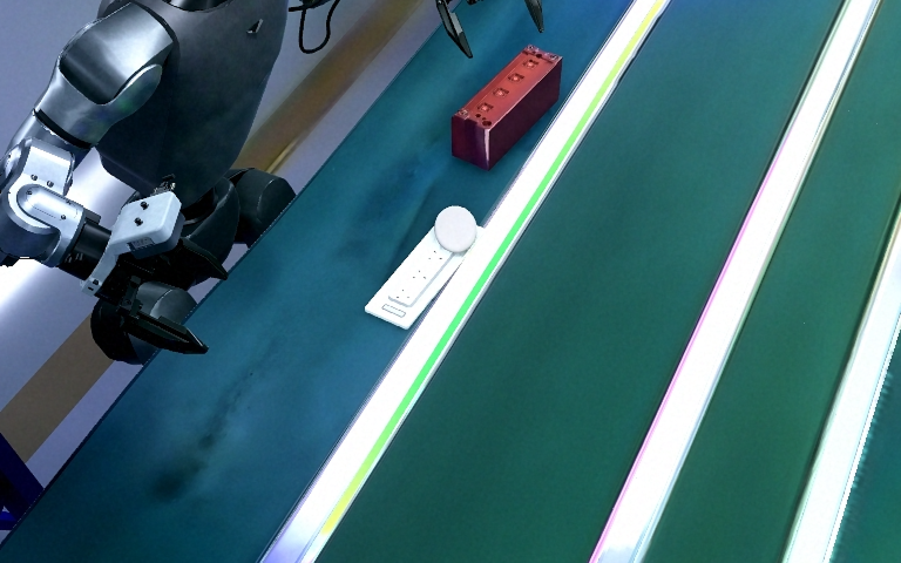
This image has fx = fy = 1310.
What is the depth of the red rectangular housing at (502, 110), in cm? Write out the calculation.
Real size: about 19.0 cm
Edge pixels: (457, 156), (558, 55)
Size in the image = sqrt((558 - 457)^2 + (156 - 55)^2) = 143 px
Distance from the camera = focal length * real size / size in the image = 1310 * 19.0 / 143 = 174.1 cm
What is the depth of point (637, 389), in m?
1.381
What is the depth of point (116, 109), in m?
1.205
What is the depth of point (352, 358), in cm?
140.4
